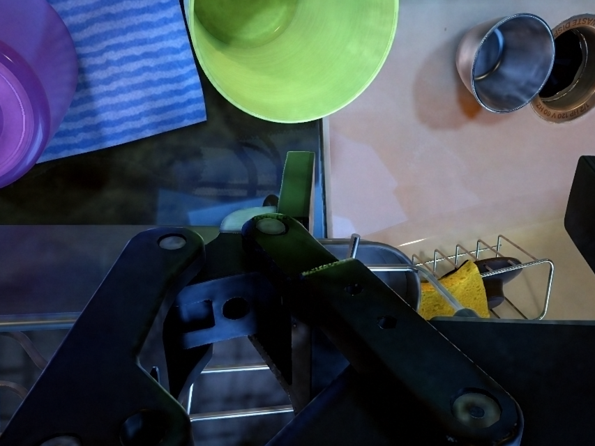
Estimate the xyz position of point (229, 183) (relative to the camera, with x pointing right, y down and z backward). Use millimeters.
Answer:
(-36, -21, -325)

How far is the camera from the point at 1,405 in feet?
1.088

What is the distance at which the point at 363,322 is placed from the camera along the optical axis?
87mm

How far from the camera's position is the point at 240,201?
332mm

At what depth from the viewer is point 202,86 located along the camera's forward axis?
0.978 ft

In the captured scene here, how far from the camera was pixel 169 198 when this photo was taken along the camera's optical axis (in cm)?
31.9

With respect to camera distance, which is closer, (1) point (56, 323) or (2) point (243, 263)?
(2) point (243, 263)

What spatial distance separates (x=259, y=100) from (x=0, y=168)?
0.095 m

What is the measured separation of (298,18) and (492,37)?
366mm

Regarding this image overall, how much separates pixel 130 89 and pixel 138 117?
0.013m

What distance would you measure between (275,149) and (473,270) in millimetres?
243

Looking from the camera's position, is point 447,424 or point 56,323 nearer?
point 447,424

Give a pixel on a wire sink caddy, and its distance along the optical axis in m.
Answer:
[536, 260], 0.531 m

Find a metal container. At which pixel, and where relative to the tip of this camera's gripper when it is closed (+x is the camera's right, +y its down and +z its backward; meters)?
[524,40], offset (0.178, -0.162, -0.413)

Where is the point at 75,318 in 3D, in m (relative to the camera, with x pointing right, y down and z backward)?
(-0.070, 0.030, -0.195)

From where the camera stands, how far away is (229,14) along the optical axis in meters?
0.284

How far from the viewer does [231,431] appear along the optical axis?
39.3 centimetres

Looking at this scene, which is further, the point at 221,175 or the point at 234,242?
the point at 221,175

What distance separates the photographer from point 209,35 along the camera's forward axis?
0.283 metres
